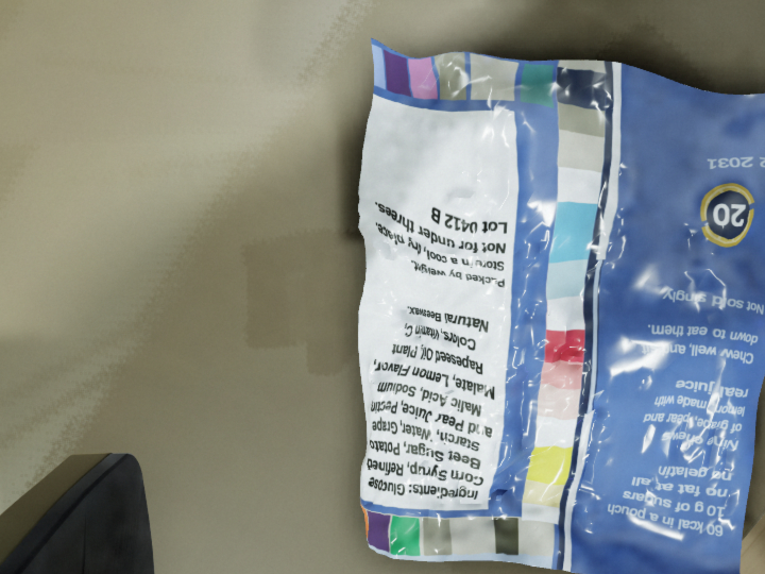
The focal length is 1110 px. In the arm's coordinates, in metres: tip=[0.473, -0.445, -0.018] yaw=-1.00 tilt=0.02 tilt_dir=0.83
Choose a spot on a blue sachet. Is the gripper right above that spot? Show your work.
Blue sachet: pixel (486, 360)
Going straight down, the gripper lands at: (541, 421)
Gap right in the image ≈ -0.008 m
Gap up in the image ≈ 0.010 m
Image right, in the arm's axes = (cos(yaw), sin(yaw)) = (cos(-1.00), sin(-1.00)) = (0.540, -0.841)
Image up, in the arm's axes = (-sin(yaw), cos(yaw)) = (0.841, 0.540)
Move = gap right * image right + gap up * image up = -0.008 * (0.540, -0.841) + 0.010 * (0.841, 0.540) = (0.004, 0.012) m
Target = tip + move = (0.473, -0.445) + (0.004, 0.012) = (0.477, -0.433) m
Length of the move = sqrt(0.004^2 + 0.012^2) = 0.013 m
Lined up (within 0.02 m)? 0.013 < 0.02, so yes
